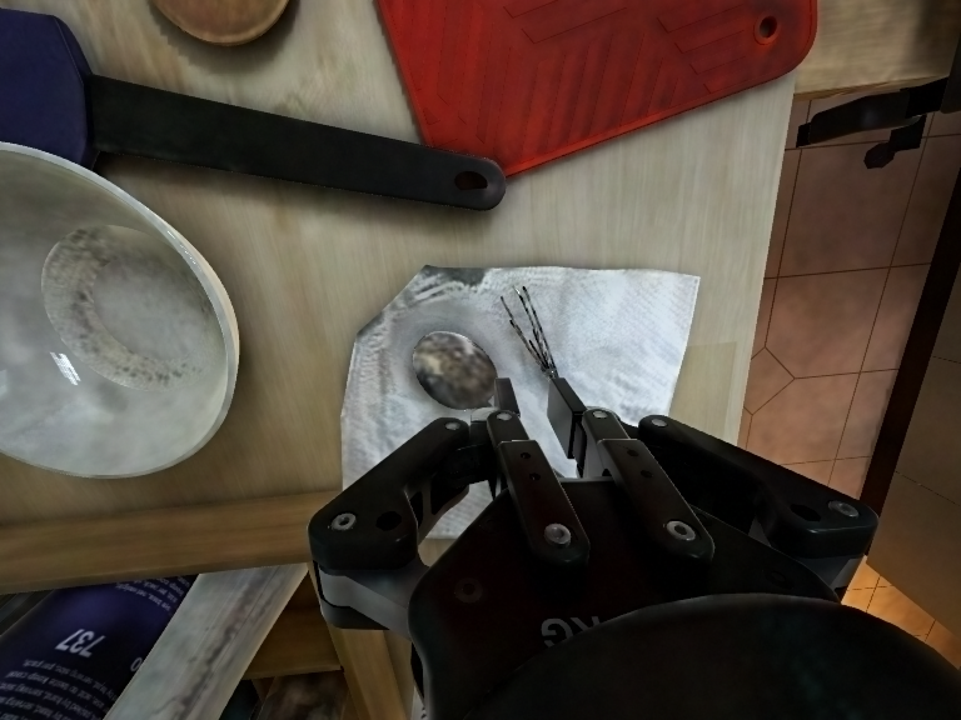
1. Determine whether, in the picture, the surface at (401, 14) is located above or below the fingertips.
above
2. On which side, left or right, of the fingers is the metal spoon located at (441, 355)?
left
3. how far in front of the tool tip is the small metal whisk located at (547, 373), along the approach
~3.6 centimetres
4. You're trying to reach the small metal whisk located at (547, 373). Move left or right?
right
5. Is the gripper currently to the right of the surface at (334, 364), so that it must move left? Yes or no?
yes
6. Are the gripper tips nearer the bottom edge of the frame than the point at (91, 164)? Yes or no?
yes
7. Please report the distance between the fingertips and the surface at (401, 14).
~18.0 centimetres
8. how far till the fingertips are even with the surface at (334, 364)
~5.0 centimetres
